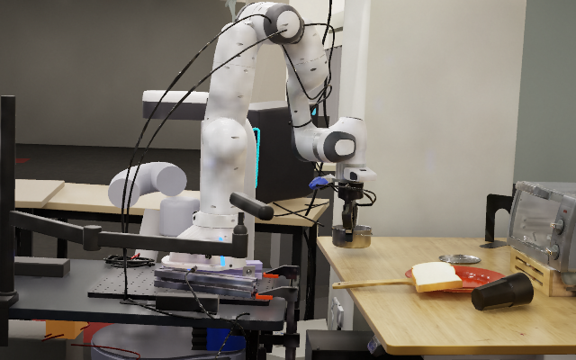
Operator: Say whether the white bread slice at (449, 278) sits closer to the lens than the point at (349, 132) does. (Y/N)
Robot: Y.
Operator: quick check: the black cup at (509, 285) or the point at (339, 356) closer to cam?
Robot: black cup at (509, 285)
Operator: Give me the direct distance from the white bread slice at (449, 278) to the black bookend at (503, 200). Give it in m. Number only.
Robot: 0.80
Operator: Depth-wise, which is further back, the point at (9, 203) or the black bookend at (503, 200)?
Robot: black bookend at (503, 200)
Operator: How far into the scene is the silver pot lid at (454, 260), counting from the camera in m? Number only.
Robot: 2.70
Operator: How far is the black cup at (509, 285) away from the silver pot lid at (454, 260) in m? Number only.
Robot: 0.53
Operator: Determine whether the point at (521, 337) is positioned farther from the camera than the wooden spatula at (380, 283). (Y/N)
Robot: N.
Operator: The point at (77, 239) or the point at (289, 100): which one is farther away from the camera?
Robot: point at (289, 100)
